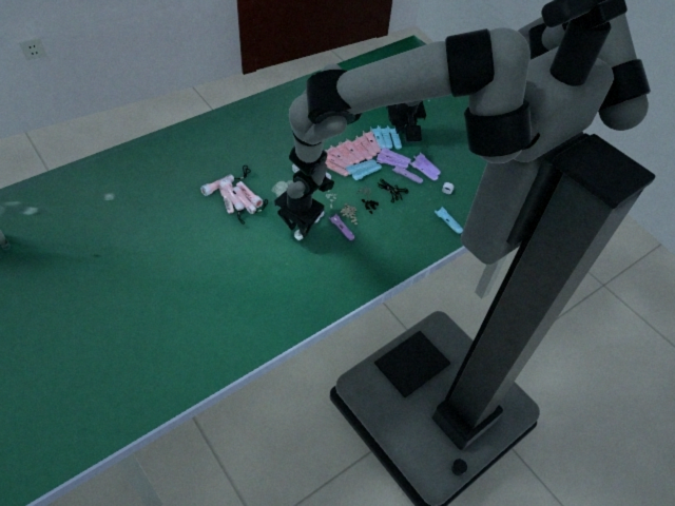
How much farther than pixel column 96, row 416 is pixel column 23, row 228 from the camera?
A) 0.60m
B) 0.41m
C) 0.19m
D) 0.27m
D
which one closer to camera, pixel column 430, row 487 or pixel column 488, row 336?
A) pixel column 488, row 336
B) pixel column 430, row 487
A
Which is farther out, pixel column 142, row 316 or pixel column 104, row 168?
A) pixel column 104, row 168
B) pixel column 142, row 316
A
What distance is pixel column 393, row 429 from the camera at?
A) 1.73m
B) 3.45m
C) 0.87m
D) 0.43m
A
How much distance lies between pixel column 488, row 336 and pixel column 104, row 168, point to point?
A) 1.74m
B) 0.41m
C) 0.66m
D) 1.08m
D
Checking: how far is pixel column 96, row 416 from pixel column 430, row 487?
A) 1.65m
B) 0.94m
B
